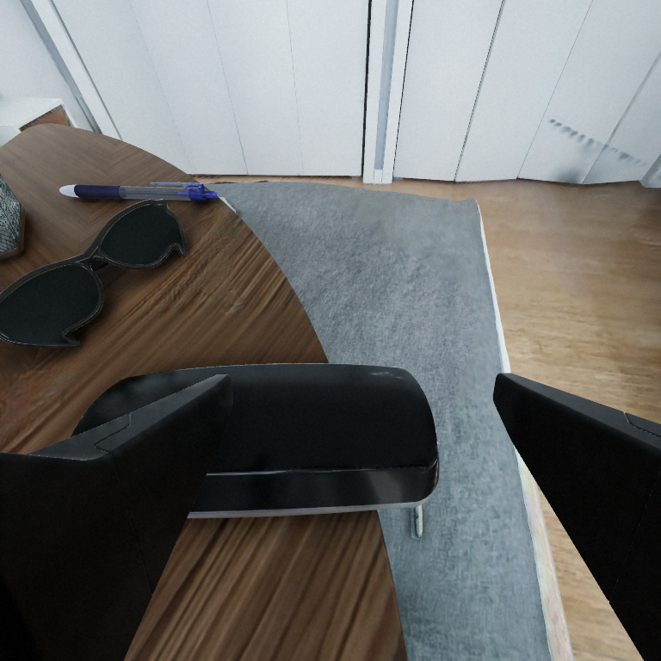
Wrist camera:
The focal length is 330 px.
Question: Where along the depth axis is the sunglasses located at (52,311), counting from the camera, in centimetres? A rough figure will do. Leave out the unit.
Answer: 20

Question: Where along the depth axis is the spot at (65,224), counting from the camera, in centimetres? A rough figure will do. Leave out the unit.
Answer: 28

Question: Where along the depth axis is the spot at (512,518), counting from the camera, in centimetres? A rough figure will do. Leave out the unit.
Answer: 59

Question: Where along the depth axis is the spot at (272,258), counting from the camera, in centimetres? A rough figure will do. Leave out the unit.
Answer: 24

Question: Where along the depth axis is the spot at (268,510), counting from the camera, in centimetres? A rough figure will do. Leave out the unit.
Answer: 13

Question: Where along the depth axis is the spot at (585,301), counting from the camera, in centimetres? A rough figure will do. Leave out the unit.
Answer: 146

